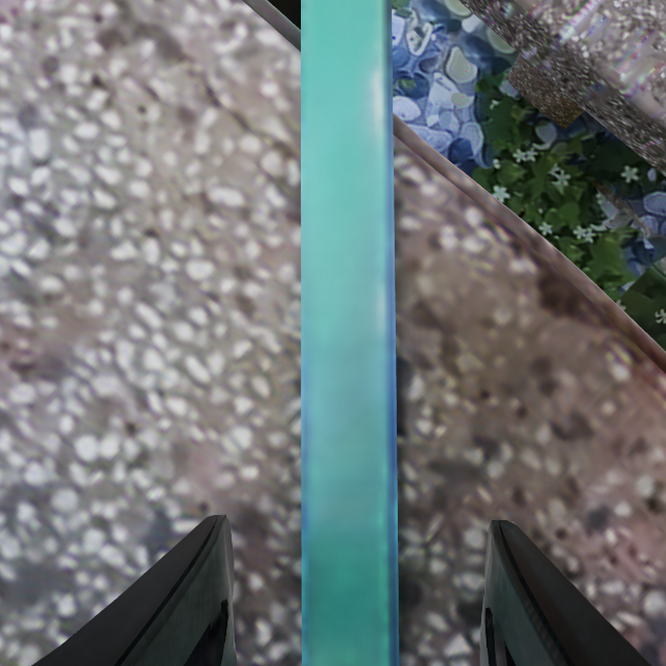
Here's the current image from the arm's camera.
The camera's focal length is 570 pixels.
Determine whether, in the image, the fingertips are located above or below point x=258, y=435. Below.
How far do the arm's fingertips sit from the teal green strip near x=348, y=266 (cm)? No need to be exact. Around 5 cm.
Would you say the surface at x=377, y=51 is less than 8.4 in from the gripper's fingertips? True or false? True.
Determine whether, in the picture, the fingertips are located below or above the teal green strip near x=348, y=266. Below.
